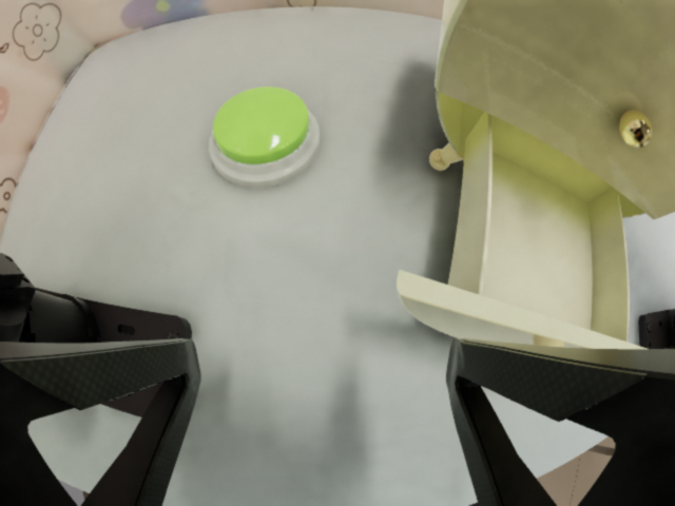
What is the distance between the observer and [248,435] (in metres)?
0.152

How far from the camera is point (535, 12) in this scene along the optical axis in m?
0.075

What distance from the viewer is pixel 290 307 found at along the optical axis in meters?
0.180

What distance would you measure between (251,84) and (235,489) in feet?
1.058

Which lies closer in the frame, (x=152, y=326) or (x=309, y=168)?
(x=152, y=326)

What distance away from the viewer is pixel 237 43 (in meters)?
0.256

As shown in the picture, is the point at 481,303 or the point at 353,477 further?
the point at 353,477

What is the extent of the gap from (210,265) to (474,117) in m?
0.228

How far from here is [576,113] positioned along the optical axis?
0.362 ft

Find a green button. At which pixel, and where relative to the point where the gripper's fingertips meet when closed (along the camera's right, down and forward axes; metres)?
(286, 130), offset (-0.030, -0.114, 0.107)

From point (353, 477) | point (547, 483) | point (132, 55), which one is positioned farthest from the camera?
point (547, 483)

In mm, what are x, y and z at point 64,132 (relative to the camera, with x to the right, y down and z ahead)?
(-302, -134, 208)

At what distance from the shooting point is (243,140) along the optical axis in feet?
0.581

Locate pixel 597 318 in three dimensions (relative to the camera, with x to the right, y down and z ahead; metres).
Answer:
(0.188, 0.048, 0.152)

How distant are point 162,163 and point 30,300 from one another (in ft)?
0.492

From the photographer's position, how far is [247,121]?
17.9cm

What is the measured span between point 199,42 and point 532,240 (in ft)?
1.264

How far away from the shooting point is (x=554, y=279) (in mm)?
165
